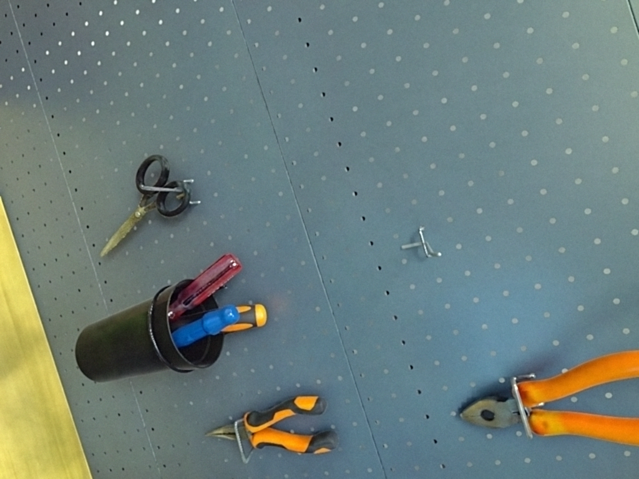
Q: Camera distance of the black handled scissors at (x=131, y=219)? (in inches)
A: 16.8 in
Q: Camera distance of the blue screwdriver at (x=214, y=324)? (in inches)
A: 13.6 in
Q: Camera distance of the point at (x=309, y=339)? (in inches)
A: 15.5 in
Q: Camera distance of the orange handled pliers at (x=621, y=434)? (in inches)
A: 10.1 in
